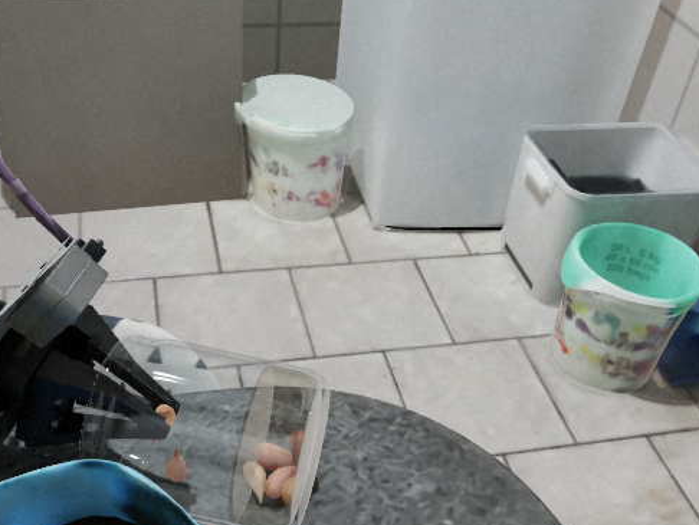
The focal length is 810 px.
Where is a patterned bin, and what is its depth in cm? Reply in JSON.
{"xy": [620, 351], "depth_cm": 165.3}
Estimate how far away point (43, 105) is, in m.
1.812
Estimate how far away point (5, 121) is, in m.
1.811
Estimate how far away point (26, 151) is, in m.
1.875
